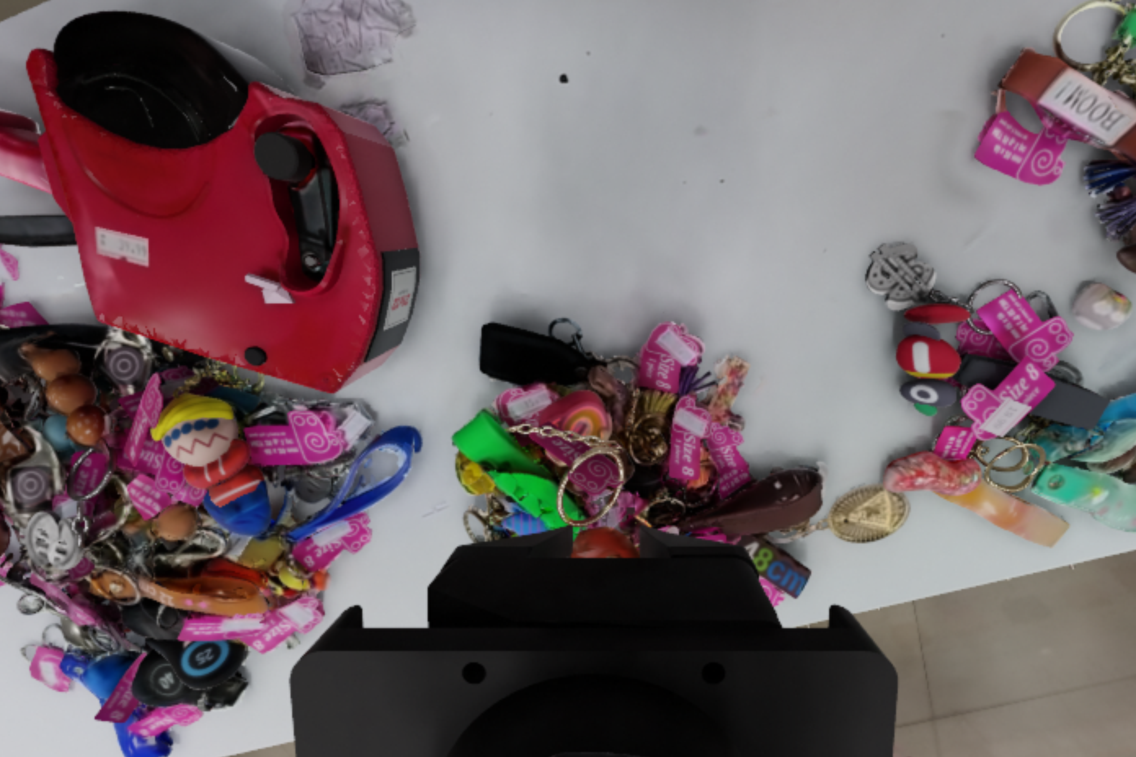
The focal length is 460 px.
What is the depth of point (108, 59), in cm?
18.1
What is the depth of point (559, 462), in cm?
22.0
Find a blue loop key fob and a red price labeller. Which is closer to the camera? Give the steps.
Blue loop key fob: pixel (405, 438), depth ~ 27.2 cm
Red price labeller: pixel (273, 281), depth ~ 20.2 cm
Comparison: 20.2 < 27.2
Closer: red price labeller
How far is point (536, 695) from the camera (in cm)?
7.5
